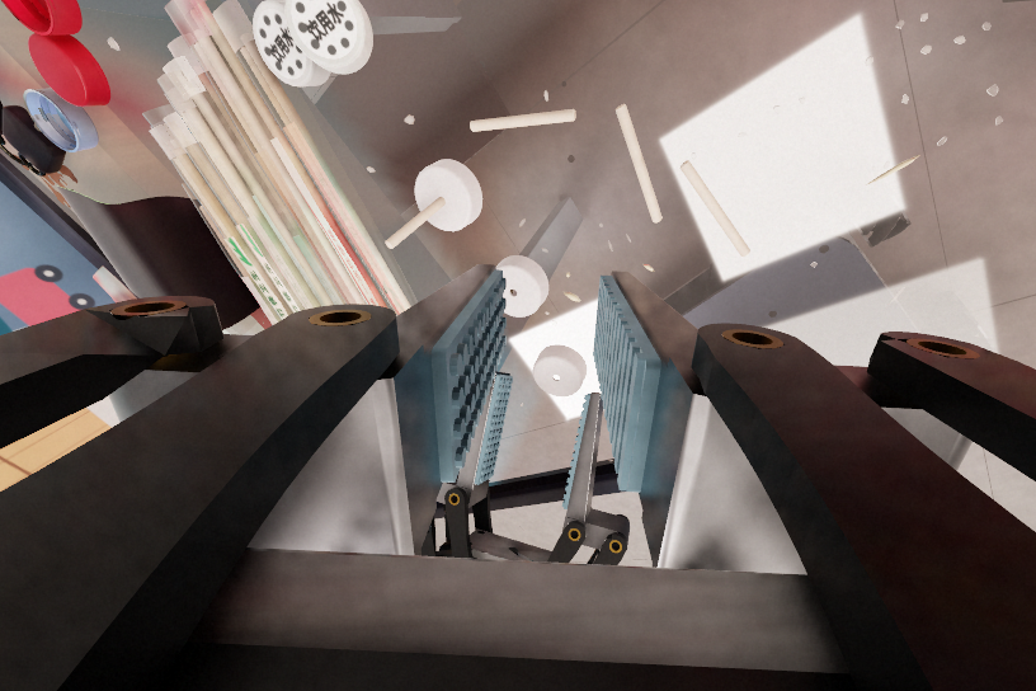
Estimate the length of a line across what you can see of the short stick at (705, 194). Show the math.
Actual size: about 4.6 cm
Edge pixels: (683, 162), (747, 255)
Size in the image = sqrt((747 - 683)^2 + (255 - 162)^2) = 113 px
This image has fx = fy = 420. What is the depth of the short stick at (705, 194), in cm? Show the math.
Distance = focal length * actual size / size in the image = 420 * 4.6 / 113 = 17.1 cm
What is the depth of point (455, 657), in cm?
1.8
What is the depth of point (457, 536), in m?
0.217
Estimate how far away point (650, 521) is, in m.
0.056
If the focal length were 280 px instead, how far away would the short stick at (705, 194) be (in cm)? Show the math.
Distance = focal length * actual size / size in the image = 280 * 4.6 / 113 = 11.4 cm
